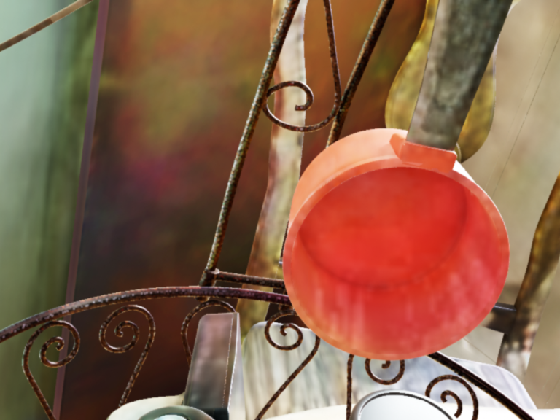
- Determine whether the red measuring cup at x=373, y=244 or pixel x=520, y=367 is closer to the camera.
- the red measuring cup at x=373, y=244
- Looking at this photo, what's the depth of pixel x=432, y=396 in centimetres?
- 101.4 cm
- I need the depth offset of pixel x=260, y=92 relative to pixel x=413, y=127, please. Measure in centimetres.
- 16.5 cm
- From the camera, how far is pixel x=284, y=114 in centimetres?
- 99.8 cm
- Tell me the distance from the camera to pixel x=276, y=263. Measure in centimetres.
- 106.3 cm
- How far does pixel x=5, y=184 lie from the point of view of this shot in centimetres?
- 102.6 cm
